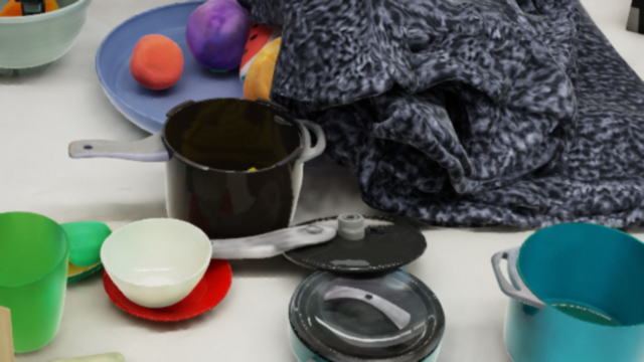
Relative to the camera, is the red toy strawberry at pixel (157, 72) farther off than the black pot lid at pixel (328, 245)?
yes

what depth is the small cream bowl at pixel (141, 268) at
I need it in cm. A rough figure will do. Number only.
85

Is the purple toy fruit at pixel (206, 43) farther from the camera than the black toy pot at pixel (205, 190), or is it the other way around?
purple toy fruit

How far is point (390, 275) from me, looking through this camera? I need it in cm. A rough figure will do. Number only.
83

